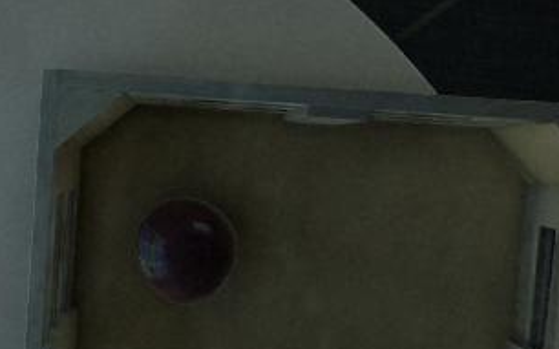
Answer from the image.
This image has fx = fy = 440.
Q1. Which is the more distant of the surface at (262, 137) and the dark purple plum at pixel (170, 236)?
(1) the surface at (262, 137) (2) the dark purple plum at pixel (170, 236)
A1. (1) the surface at (262, 137)

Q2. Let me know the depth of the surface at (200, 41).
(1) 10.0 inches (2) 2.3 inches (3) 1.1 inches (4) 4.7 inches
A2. (1) 10.0 inches

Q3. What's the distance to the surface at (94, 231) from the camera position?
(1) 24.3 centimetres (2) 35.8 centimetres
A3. (1) 24.3 centimetres

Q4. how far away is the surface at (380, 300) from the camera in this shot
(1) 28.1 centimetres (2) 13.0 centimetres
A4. (1) 28.1 centimetres

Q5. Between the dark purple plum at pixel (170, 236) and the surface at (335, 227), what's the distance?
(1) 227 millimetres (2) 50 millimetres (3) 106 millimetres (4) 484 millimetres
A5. (3) 106 millimetres

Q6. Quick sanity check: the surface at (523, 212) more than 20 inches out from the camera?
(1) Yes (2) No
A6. (2) No

